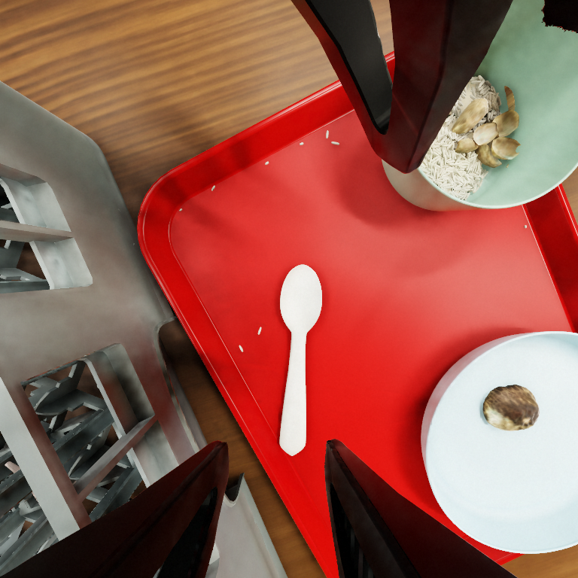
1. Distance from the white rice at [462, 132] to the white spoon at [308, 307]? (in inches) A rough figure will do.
7 inches
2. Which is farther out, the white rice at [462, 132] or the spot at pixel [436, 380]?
the spot at pixel [436, 380]
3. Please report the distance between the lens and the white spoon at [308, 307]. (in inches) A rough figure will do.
7 inches
